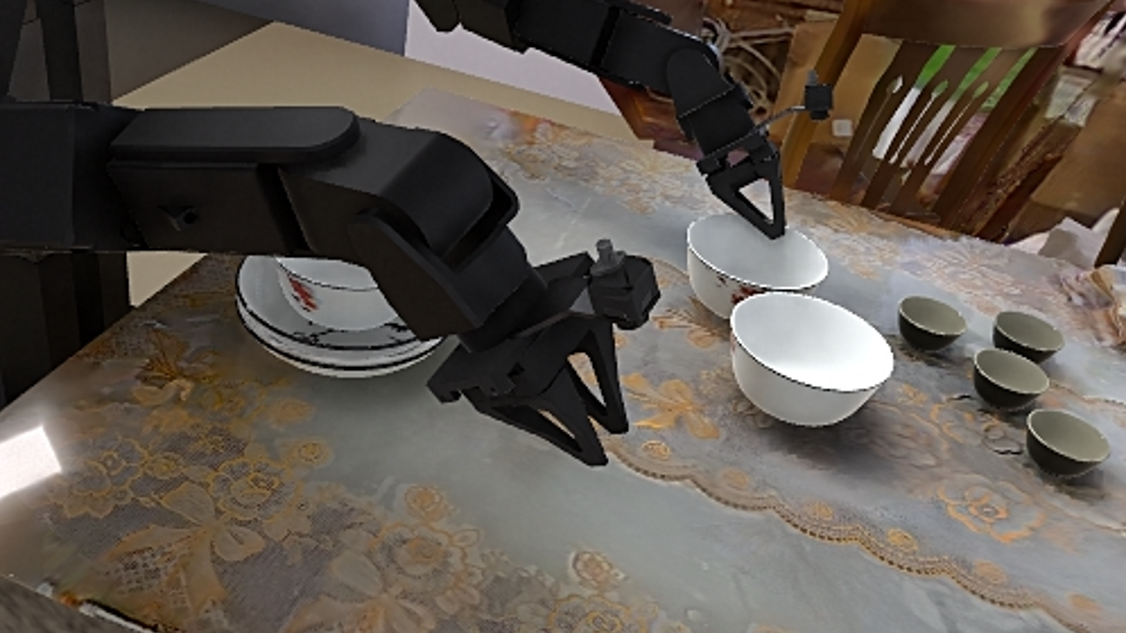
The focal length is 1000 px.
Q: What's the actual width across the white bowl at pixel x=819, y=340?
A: 13.0 centimetres
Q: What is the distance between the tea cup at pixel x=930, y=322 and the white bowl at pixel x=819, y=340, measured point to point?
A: 16.2 centimetres
